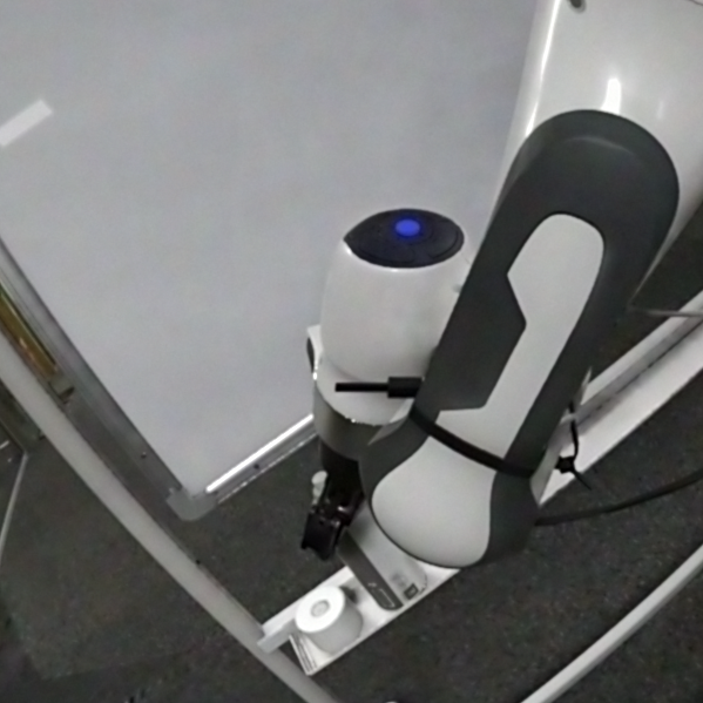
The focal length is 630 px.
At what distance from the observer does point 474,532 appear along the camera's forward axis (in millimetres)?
295

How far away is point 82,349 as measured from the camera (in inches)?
20.98

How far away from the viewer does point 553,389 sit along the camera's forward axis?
0.241 metres

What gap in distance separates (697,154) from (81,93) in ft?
1.579

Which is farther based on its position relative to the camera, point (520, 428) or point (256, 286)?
point (256, 286)

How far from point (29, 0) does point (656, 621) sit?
140.8cm

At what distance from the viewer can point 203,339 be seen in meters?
0.568

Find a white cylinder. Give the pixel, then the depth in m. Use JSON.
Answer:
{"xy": [342, 628], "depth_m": 0.623}

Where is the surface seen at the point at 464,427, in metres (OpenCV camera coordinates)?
(0.049, 0.033, 0.270)

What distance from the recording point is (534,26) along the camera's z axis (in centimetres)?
22.2

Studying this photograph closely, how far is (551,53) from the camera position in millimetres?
207

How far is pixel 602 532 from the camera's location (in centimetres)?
138.0

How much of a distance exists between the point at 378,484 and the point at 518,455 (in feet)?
0.267

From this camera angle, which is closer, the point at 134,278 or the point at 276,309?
the point at 134,278

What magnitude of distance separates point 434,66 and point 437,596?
1.271 m

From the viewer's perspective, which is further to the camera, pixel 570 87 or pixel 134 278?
pixel 134 278

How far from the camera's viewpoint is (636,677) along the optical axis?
40.33 inches

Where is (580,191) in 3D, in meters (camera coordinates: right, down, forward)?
(0.076, -0.055, 0.198)
